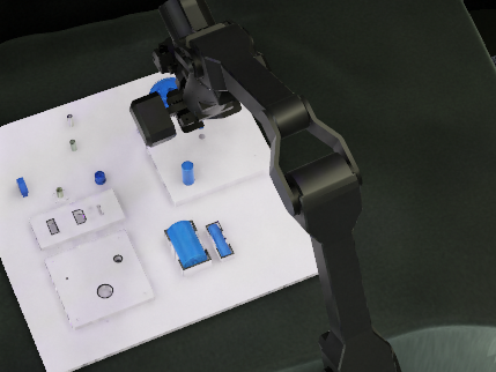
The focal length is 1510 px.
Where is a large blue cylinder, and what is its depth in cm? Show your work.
Location: (183, 232)
Endpoints: (175, 222), (195, 263)
Size in pixels = √((195 − 175)² + (263 − 222)²) = 46 px
Physical size ≈ 6.0 cm
Depth = focal length × physical size ÷ size in pixels = 1510 × 6.0 ÷ 46 = 197.0 cm
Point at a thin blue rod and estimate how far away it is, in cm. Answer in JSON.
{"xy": [216, 235], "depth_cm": 196.7}
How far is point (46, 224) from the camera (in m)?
1.97
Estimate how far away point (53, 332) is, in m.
1.89
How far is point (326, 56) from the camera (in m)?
2.17
